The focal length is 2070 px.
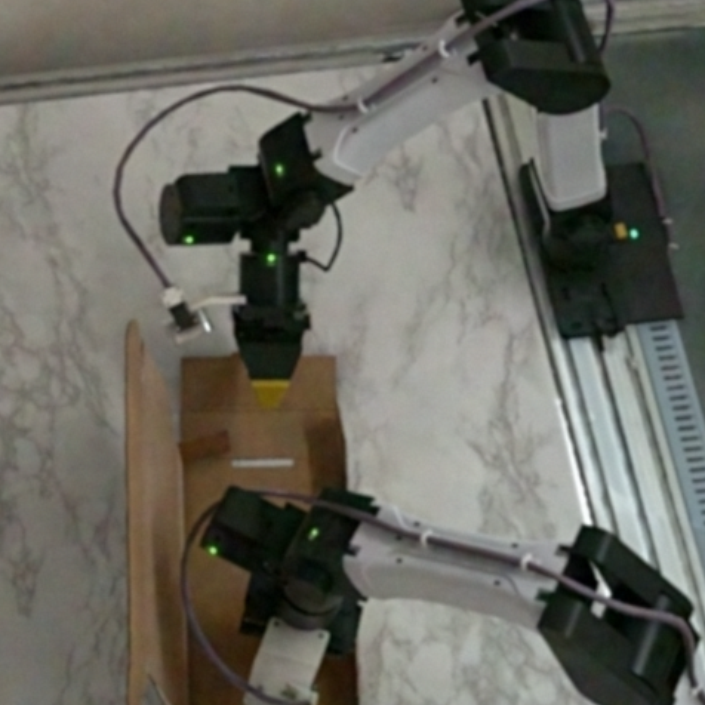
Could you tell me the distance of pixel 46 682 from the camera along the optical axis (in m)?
1.851

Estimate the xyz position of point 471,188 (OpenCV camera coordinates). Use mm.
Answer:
(122, -168, 2126)

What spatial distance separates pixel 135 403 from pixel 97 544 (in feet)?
0.777

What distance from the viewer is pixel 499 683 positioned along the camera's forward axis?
6.206ft

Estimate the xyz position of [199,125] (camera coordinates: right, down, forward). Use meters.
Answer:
(-0.159, -0.235, 2.130)

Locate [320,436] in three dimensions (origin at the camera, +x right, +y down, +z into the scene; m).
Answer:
(-0.031, 0.080, 1.983)

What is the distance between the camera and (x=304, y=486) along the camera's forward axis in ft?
6.424

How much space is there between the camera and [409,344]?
6.688ft

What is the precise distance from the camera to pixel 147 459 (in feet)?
5.736

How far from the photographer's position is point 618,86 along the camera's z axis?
219.9 centimetres

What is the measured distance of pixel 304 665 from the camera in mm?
1769

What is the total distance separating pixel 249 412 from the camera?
198.6 cm

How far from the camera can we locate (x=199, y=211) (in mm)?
1817
